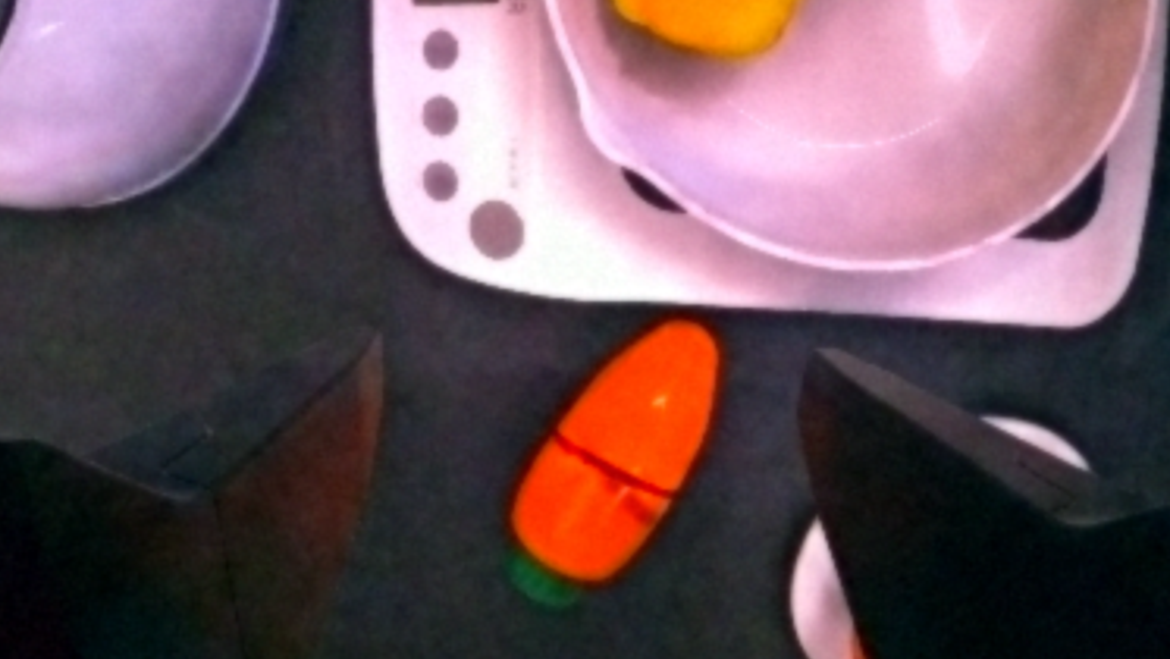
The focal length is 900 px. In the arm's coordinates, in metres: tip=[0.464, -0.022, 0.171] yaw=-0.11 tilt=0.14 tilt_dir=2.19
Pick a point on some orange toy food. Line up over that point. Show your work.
Orange toy food: at (657, 447)
Going straight down, the gripper lands at: (602, 239)
Gap right in the image ≈ 0.017 m
Gap up in the image ≈ -0.048 m
Image right, in the arm's axes = (cos(yaw), sin(yaw)) = (cos(-0.11), sin(-0.11)) = (0.994, -0.110)
Image up, in the arm's axes = (-sin(yaw), cos(yaw)) = (0.110, 0.994)
Move = gap right × image right + gap up × image up = 0.017 × (0.994, -0.110) + (-0.048) × (0.110, 0.994) = (0.012, -0.050) m
Goal = tip + move = (0.464, -0.022) + (0.012, -0.050) = (0.476, -0.072) m
Distance to move = √(0.012² + (-0.050)²) = 0.051 m
Lined up already (within 0.02 m)? 0.051 ≥ 0.02, so no
